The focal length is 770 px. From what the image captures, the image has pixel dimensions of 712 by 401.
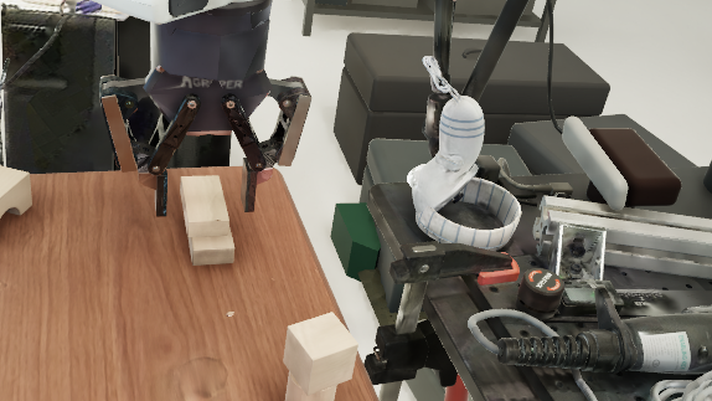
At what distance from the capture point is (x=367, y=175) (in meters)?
1.868

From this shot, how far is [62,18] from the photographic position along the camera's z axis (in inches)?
57.73

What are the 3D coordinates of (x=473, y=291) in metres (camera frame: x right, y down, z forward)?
(0.094, 0.073, 0.621)

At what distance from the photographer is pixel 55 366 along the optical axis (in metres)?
0.472

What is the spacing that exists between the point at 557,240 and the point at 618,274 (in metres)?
0.068

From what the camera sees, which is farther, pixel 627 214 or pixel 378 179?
pixel 378 179

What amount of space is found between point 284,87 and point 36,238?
0.681 feet

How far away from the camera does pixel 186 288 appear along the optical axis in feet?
1.786

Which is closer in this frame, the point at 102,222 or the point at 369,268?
the point at 102,222

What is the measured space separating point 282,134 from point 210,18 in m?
0.134

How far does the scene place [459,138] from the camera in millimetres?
651

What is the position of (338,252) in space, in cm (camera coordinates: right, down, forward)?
(-4.2, 12.2, 183.2)

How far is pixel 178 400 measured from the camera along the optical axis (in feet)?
1.520

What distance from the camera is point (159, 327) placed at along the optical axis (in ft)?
1.674

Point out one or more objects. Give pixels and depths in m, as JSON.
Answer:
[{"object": "brown block", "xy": [602, 150], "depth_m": 0.683}]

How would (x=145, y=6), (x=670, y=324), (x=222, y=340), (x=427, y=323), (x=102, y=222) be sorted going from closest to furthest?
(x=145, y=6)
(x=222, y=340)
(x=670, y=324)
(x=102, y=222)
(x=427, y=323)

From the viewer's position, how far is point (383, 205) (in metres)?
0.714

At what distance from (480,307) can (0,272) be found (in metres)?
0.346
